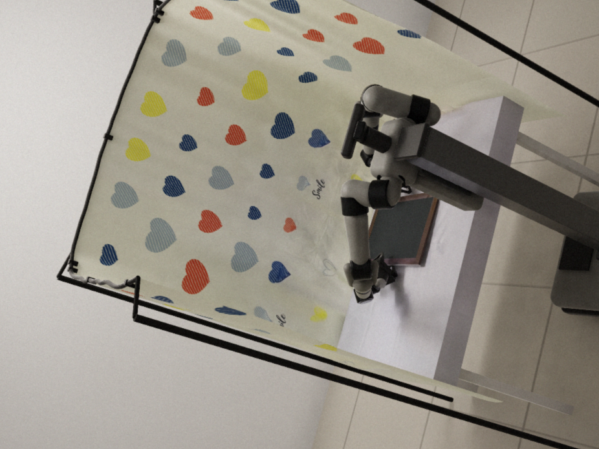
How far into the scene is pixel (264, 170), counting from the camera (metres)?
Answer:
3.46 m.
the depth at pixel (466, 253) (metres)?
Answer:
3.04 m.
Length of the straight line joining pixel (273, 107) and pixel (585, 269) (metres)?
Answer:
1.36 m.
